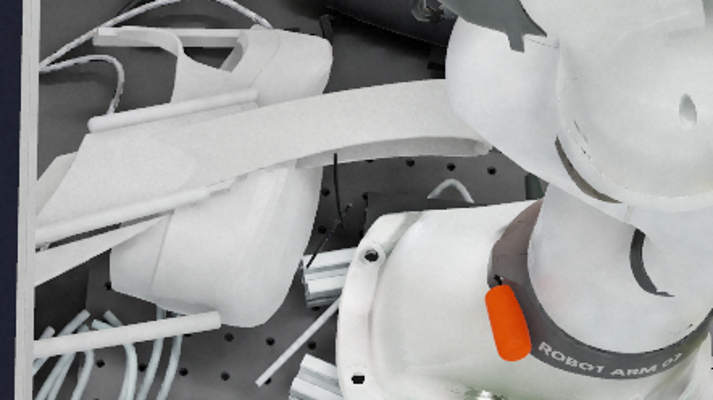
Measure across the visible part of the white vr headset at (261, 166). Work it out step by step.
Real span ≈ 18.3 cm
Edges: (260, 26), (264, 322)
Span in the image = √((264 − 260)² + (322 − 26)²) = 296 px
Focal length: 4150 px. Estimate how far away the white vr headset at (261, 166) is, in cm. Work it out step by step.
Depth = focal length × real span / span in the image = 4150 × 18.3 / 296 = 256.6 cm
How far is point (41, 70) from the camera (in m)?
2.585
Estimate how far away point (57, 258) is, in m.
2.439
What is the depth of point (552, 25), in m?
1.887
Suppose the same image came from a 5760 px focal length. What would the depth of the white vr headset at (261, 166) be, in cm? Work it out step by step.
Depth = focal length × real span / span in the image = 5760 × 18.3 / 296 = 356.1 cm
